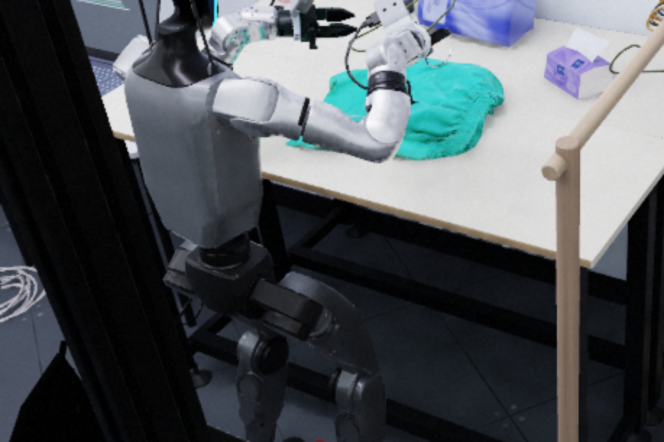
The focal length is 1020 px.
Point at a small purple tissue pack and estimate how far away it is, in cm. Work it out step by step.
Location: (576, 58)
Opposite edges: (564, 90), (599, 37)
Apparent size = √((599 − 564)² + (90 − 37)²) = 64 px
True size ≈ 12.5 cm
Distance from the camera = focal length × true size / apparent size = 1020 × 12.5 / 64 = 199.2 cm
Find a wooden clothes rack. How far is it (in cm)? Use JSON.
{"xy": [567, 213], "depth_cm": 130.4}
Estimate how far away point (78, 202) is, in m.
0.765
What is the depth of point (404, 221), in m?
2.985
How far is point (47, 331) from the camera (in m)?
2.826
